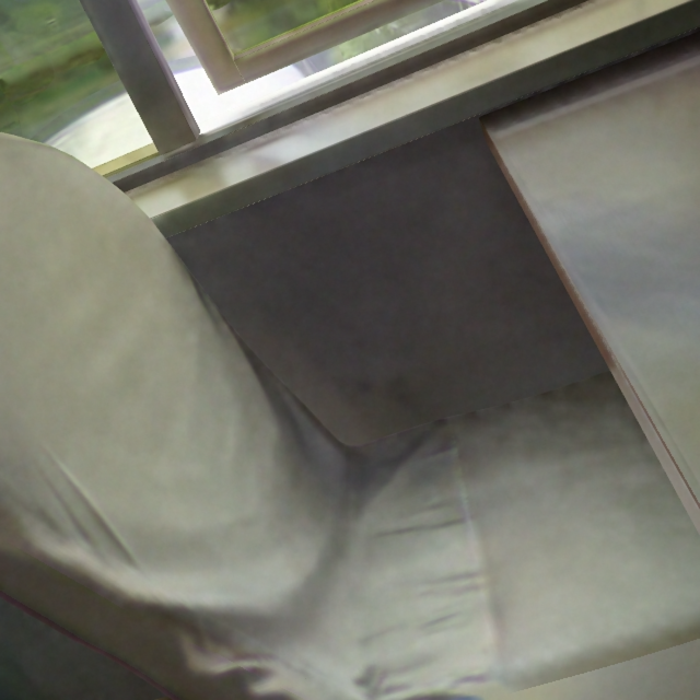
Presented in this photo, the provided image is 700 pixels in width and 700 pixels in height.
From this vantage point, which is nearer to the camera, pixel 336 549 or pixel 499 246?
pixel 336 549

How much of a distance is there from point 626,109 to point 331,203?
325 millimetres

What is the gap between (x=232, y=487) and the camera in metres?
0.686

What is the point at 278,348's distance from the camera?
95.7 centimetres

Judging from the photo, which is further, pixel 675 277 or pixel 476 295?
pixel 476 295

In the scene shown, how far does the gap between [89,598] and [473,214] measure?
0.572 m

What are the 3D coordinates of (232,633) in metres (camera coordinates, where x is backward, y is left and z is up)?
(-0.570, 0.087, -0.209)

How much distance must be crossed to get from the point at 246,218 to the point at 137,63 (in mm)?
231

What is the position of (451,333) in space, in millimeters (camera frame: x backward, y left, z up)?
(-949, -124, 21)

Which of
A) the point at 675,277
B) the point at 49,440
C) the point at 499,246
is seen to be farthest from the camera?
the point at 499,246

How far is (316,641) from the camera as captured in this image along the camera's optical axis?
670 mm

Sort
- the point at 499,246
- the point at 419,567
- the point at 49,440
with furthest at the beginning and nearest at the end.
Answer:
1. the point at 499,246
2. the point at 419,567
3. the point at 49,440

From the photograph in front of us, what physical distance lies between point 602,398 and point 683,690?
30.8 centimetres

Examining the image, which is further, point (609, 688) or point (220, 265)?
point (220, 265)

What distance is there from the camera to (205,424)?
27.44 inches

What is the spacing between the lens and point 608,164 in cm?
59.1

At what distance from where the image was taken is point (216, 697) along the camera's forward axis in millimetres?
580

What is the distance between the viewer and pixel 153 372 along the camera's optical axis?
66.5 cm

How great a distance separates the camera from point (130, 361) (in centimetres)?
64.3

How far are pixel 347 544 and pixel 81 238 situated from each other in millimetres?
401

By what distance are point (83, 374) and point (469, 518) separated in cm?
40.5

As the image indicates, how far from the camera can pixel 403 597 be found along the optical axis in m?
0.734

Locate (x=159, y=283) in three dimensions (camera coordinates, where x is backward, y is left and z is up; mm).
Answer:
(-763, 188, 65)
